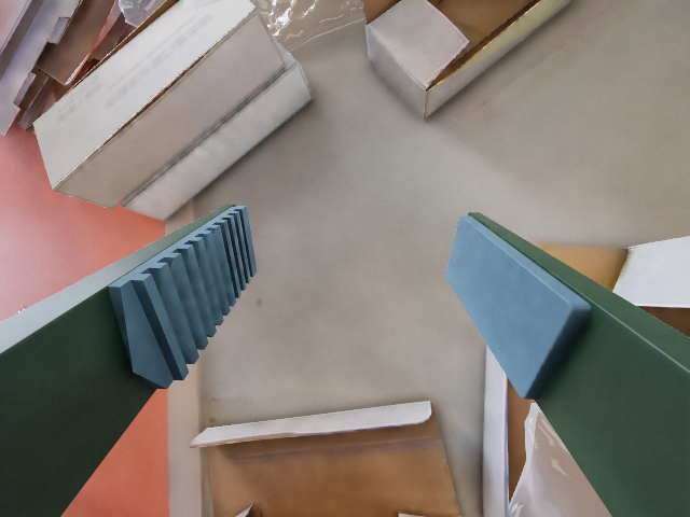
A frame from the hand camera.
### Camera-to-white cardboard box at <180, 173> range?
Close to 25 centimetres.

### hey which is further back, the point at <329, 83> or the point at <156, 122>
The point at <329, 83> lies farther out.

### How far back from the point at <656, 278> is the point at <210, 131> along the optical axis?
8 centimetres more distance.

### Please compare the point at <188, 377> and the point at <82, 124> and say which is nearer to the camera.
the point at <82, 124>

### please estimate depth for the point at <240, 321>
Depth: 26 centimetres.

